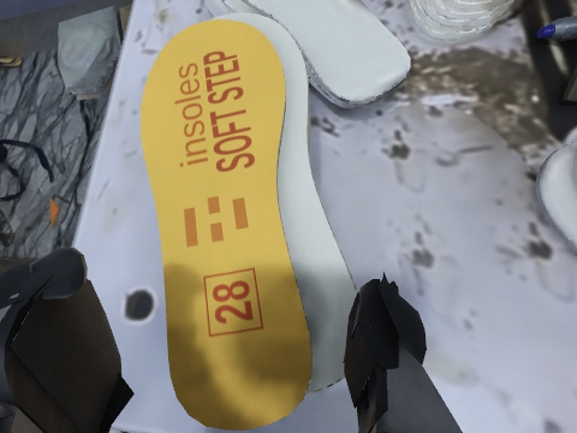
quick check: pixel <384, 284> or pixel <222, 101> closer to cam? Pixel <384, 284> is closest.
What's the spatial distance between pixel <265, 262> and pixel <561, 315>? Just about 6.2 inches.
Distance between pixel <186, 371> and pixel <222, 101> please I get 4.8 inches.
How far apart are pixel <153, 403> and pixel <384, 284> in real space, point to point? roughly 6.0 inches
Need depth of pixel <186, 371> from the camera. Roughly 4.3 inches from the viewpoint.
